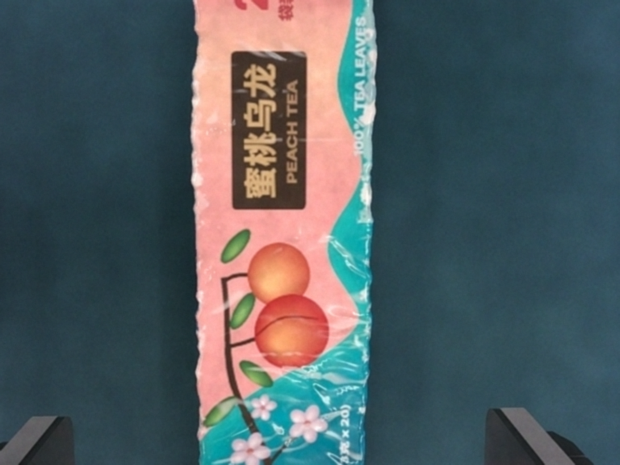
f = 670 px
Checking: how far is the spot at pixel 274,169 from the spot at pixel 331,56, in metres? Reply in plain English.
Looks like 0.037 meters.
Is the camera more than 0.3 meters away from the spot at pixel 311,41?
Nope.
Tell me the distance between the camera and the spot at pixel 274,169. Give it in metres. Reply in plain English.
Looks like 0.200 meters.
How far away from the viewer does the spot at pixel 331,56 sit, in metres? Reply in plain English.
0.195 meters or so.
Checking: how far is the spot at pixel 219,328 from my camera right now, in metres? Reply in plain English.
Estimated at 0.205 meters.
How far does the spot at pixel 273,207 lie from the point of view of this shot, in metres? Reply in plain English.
0.201 meters or so.
